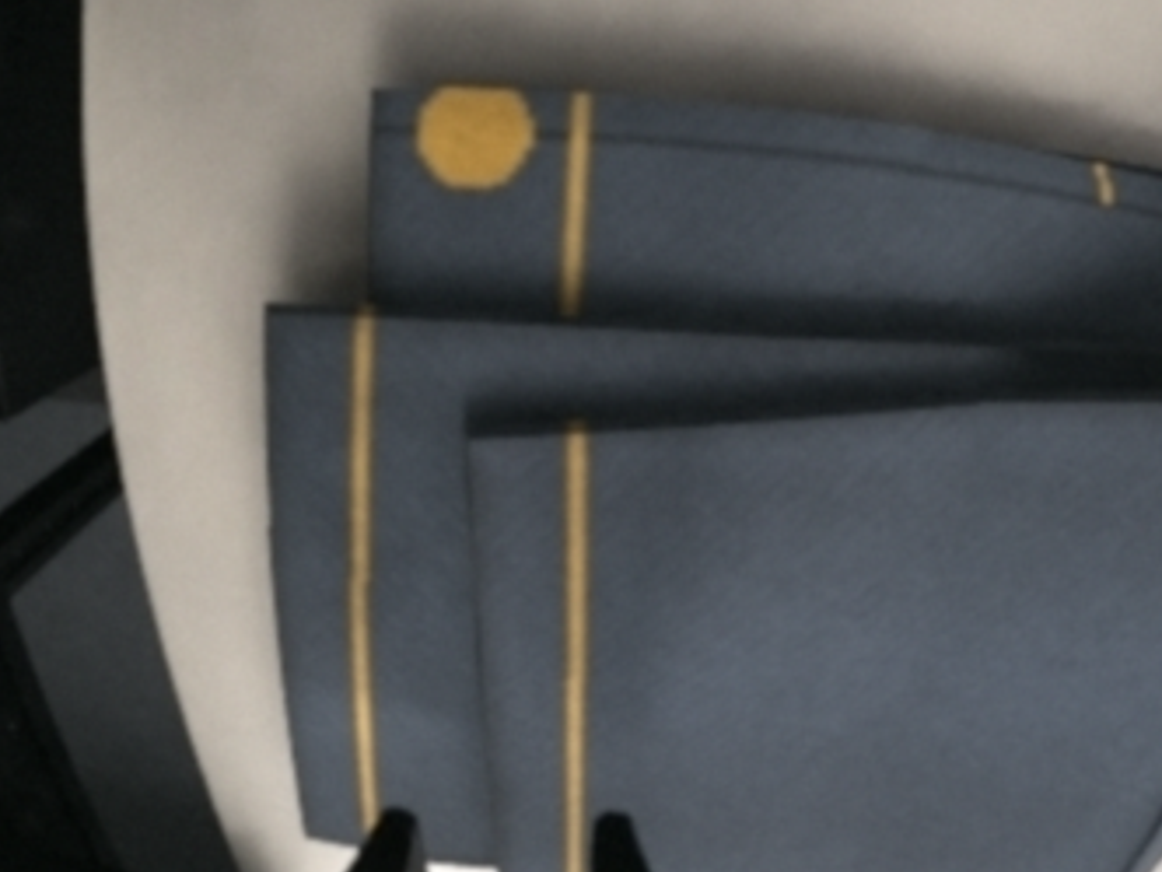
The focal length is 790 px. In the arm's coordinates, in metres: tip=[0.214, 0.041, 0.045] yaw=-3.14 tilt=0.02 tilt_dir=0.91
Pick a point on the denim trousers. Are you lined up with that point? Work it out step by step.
Denim trousers: at (638, 443)
Where the gripper would land: (516, 774)
Gap right in the image: about 0.019 m
Gap up in the image: about 0.066 m
Image right, in the arm's axes = (cos(yaw), sin(yaw)) = (cos(-3.14), sin(-3.14)) = (-1.000, -0.002)
Image up, in the arm's axes = (-sin(yaw), cos(yaw)) = (0.002, -1.000)
Move = gap right * image right + gap up * image up = 0.019 * (-1.000, -0.002) + 0.066 * (0.002, -1.000) = (-0.019, -0.066) m
Goal = tip + move = (0.214, 0.041) + (-0.019, -0.066) = (0.195, -0.025) m
Distance to move = sqrt((-0.019)^2 + (-0.066)^2) = 0.069 m
Lined up (within 0.02 m)? 0.069 >= 0.02, so no
